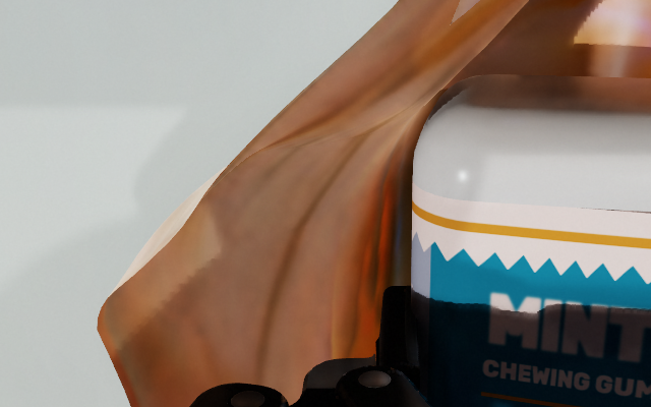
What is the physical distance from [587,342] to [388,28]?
0.062 meters

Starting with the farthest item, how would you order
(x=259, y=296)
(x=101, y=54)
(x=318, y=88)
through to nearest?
1. (x=101, y=54)
2. (x=259, y=296)
3. (x=318, y=88)

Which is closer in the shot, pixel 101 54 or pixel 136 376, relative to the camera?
pixel 136 376

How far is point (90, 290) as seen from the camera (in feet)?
0.838

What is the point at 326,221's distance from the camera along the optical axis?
17.7 centimetres

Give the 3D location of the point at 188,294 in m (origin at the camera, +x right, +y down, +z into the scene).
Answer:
(-0.025, 0.016, 0.144)

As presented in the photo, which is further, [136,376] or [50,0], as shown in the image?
[50,0]

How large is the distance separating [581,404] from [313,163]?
6.3cm

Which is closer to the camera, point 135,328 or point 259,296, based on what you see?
point 135,328

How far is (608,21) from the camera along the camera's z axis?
0.179 meters

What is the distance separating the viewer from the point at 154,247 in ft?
0.343

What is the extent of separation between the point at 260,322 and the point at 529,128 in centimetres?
7.6

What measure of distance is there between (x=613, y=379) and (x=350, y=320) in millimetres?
89

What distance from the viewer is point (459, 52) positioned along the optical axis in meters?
0.128

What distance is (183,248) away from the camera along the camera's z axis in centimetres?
13.9

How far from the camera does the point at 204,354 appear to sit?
151 mm

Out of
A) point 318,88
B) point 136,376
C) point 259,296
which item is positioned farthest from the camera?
point 259,296

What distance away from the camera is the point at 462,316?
0.135 metres

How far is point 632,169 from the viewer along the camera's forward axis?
11.9 cm

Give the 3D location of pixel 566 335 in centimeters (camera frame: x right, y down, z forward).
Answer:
(4.0, 2.2, 13.0)

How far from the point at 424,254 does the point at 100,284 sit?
0.483 feet

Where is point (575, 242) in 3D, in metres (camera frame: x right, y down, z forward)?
(0.040, 0.006, 0.124)

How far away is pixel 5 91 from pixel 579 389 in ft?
0.625
